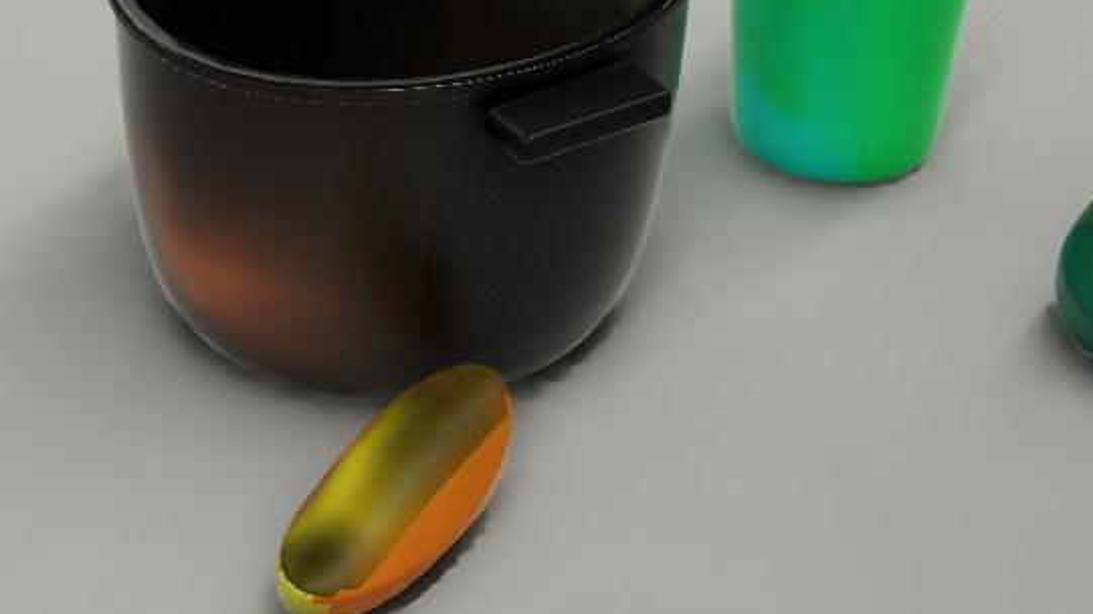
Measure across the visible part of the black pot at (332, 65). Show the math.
Physical span ≈ 10.9 cm
Edge pixels: (127, 145), (680, 66)
Span in the image = √((680 - 127)² + (145 - 66)²) = 559 px
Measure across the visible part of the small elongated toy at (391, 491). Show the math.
Physical span ≈ 2.7 cm
Edge pixels: (347, 447), (448, 548)
Span in the image = √((448 - 347)² + (548 - 447)²) = 143 px
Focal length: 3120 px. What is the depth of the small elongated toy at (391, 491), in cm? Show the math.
Distance from the camera = focal length × physical span / span in the image = 3120 × 2.7 / 143 = 58.9 cm
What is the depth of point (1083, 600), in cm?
56.8
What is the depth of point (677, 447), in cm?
60.8
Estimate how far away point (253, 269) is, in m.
0.602
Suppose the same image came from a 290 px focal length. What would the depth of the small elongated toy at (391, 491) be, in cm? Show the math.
Distance from the camera = focal length × physical span / span in the image = 290 × 2.7 / 143 = 5.5 cm
